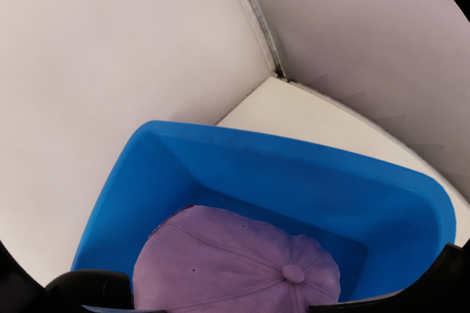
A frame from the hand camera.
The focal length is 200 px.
<question>wrist cam: the point at (185, 150) above or below the jaws' center line, how far
Spell it out.</question>
<answer>Eight centimetres up.</answer>
<question>Are my fingertips within 6 centimetres of the point at (373, 182)?</question>
<answer>No.</answer>
<question>How far does the hand have to reach forward to get level with the point at (185, 150)? Spell it out.</question>
<answer>Thirteen centimetres.</answer>
<question>Tell me how far the end effector's fingertips are from the point at (341, 168). Spell it out.</question>
<answer>Ten centimetres.</answer>
<question>Which way must you shift to be aligned with the point at (185, 150): left or right?</question>
<answer>Left.</answer>
